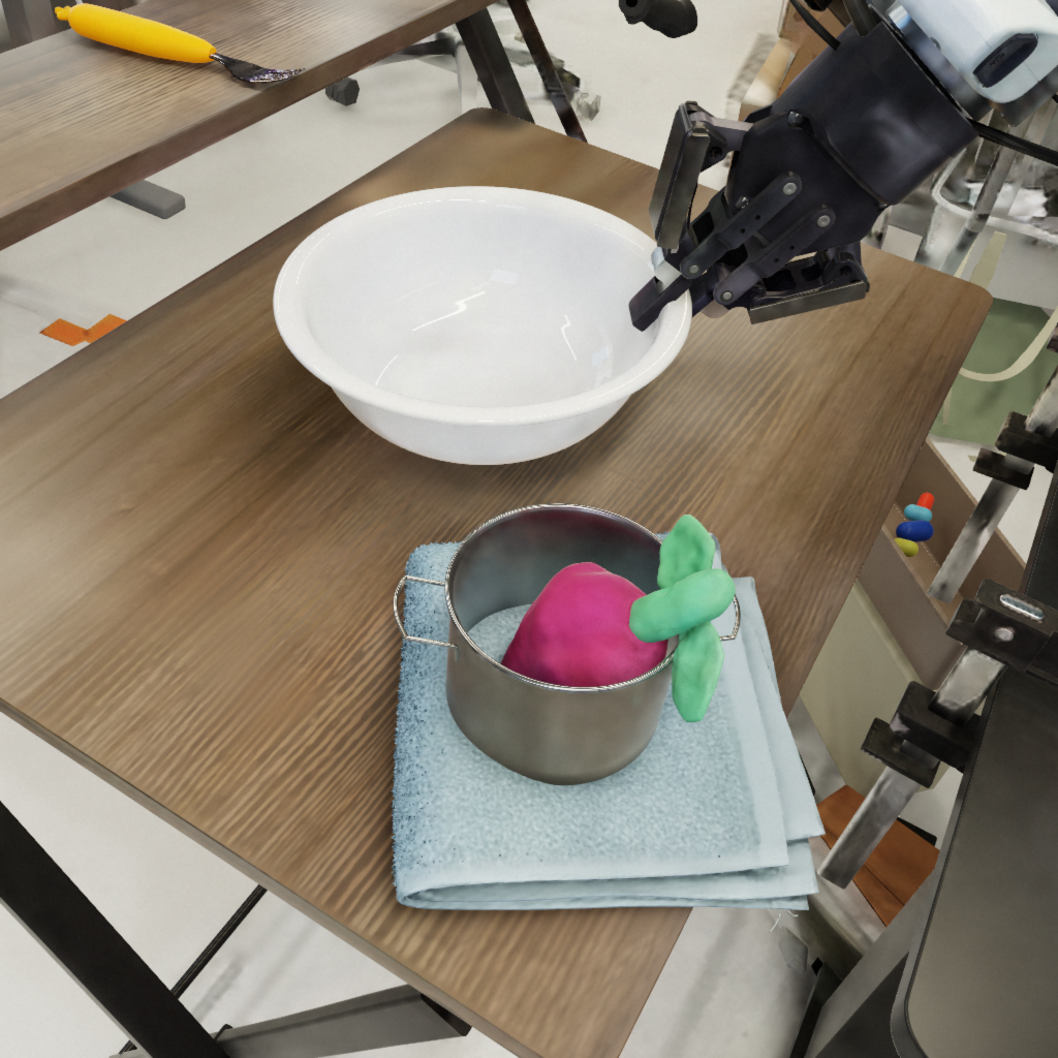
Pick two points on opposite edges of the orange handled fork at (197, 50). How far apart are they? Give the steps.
Physical span ~ 14.5 cm
Opposite edges: (54, 11), (291, 77)
Span in the image = sqrt((291 - 54)**2 + (77 - 11)**2) = 246 px
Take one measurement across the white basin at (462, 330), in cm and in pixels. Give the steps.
Physical span ~ 20.0 cm
Opposite edges: (276, 325), (691, 325)
Span in the image = 691 - 276 = 415 px
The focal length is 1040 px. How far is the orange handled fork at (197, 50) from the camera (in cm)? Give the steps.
Distance from the camera = focal length * physical span / span in the image = 1040 * 14.5 / 246 = 61.3 cm
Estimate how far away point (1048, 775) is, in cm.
43.4
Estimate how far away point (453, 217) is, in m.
0.59
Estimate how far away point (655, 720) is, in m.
0.42
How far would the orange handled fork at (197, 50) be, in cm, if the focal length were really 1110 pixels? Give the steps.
Distance from the camera = focal length * physical span / span in the image = 1110 * 14.5 / 246 = 65.4 cm
